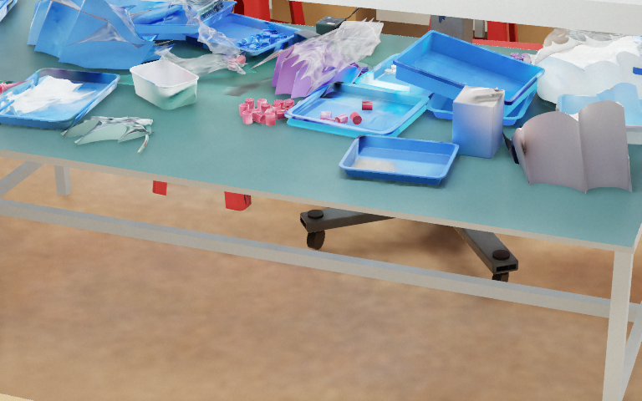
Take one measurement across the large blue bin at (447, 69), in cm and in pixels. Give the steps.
True span ≈ 38.2 cm
Opposite edges: (403, 50), (528, 94)
Span in the image = √((528 - 403)² + (94 - 50)²) = 133 px
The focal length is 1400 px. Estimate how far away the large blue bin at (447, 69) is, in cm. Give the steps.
Distance from the camera = focal length × true span / span in the image = 1400 × 38.2 / 133 = 402.1 cm
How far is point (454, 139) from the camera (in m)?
3.719
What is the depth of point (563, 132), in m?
3.544
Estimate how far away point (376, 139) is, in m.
3.778
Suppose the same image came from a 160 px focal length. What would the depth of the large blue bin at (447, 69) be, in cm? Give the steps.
Distance from the camera = focal length × true span / span in the image = 160 × 38.2 / 133 = 46.0 cm
